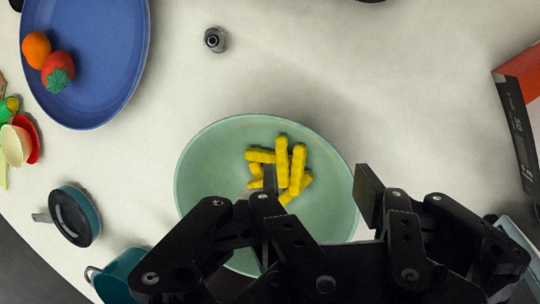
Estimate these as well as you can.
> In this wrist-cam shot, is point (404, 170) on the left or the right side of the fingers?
right
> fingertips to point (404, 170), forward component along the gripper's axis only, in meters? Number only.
0.119
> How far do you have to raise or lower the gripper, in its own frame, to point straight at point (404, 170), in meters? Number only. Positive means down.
0.054
